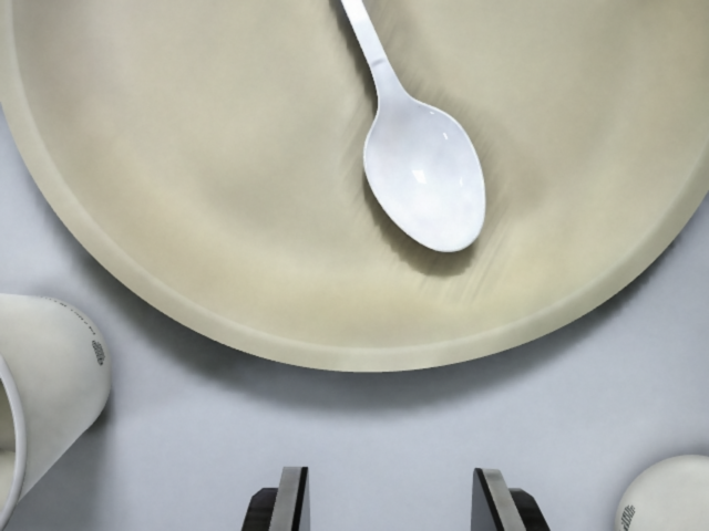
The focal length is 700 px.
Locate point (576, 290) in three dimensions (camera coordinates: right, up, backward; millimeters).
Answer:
(73, -8, -229)

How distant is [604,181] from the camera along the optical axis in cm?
24.3

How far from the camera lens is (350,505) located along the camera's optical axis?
251mm

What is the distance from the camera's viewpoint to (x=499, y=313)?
0.752ft

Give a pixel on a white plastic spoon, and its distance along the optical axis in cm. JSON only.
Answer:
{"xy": [432, 184], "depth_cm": 24.2}

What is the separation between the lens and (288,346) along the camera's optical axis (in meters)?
0.222

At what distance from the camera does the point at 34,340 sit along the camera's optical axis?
0.629 feet

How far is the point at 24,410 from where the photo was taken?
16.9cm

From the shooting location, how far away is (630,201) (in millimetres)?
237

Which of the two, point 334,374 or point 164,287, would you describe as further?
point 334,374

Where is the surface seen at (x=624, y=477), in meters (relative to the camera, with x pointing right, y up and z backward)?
(0.096, -0.076, -0.250)

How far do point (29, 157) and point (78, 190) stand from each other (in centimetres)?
1.8

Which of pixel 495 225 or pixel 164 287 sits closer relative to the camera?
pixel 164 287

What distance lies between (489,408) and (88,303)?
0.148 meters

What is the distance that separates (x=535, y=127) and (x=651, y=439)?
0.118 metres

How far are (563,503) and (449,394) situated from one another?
0.186ft

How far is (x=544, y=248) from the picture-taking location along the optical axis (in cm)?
24.0
